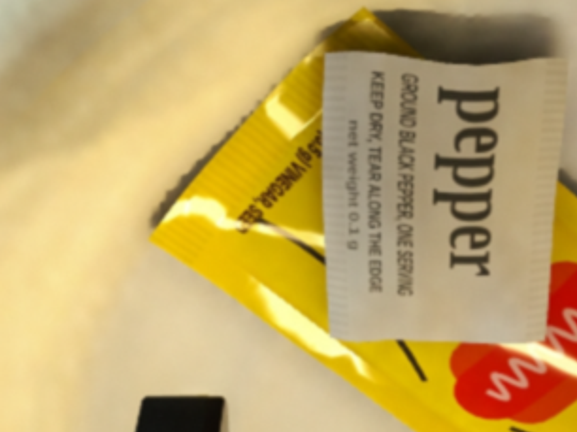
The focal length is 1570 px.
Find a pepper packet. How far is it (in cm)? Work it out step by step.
Position in the image: (410, 206)
Edge pixels: (322, 195), (554, 204)
Size in the image = sqrt((554 - 322)**2 + (204 - 195)**2) = 232 px
Real size ~ 2.5 cm
Distance = focal length * real size / size in the image = 1570 * 2.5 / 232 = 16.9 cm
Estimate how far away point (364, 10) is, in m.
0.156
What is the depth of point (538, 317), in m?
0.174
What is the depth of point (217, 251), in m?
0.172
